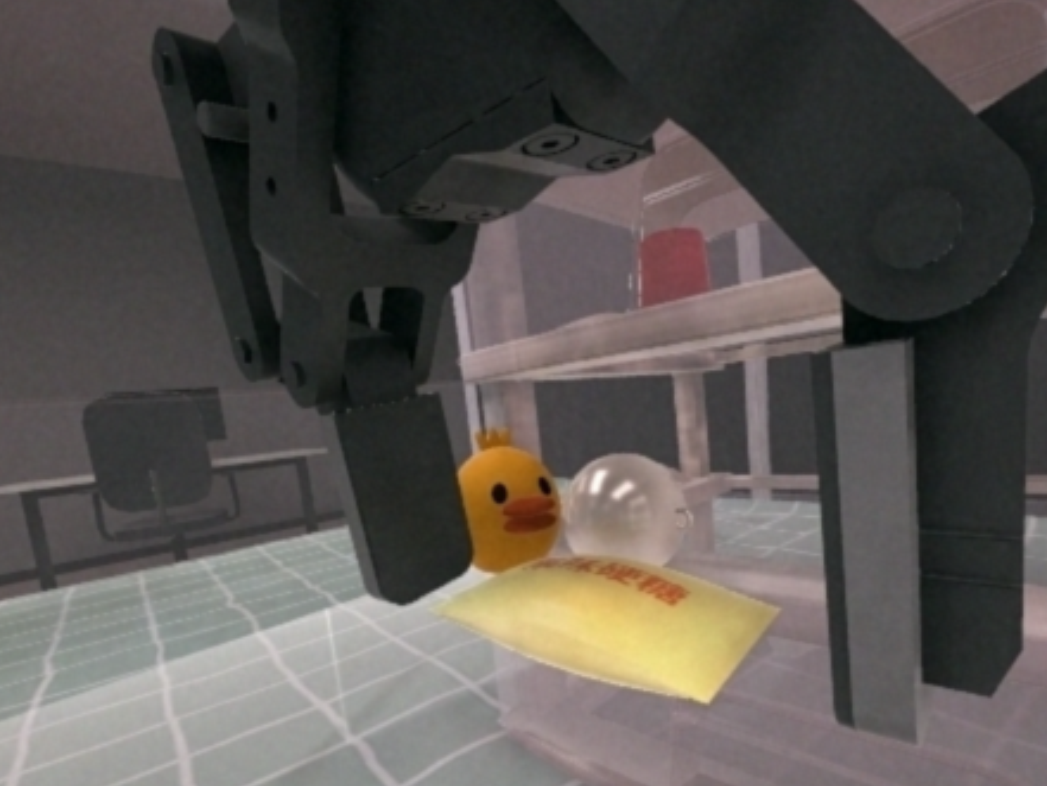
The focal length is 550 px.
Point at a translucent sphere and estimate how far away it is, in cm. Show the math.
Position in the image: (599, 495)
Edge pixels: (565, 496), (693, 517)
Span in pixels = √((693 − 565)² + (517 − 496)²) = 130 px
True span ≈ 2.9 cm
Distance from the camera = focal length × true span ÷ span in pixels = 550 × 2.9 ÷ 130 = 12.3 cm
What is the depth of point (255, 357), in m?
0.104
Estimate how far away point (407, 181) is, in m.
0.069
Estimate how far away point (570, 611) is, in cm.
8.1
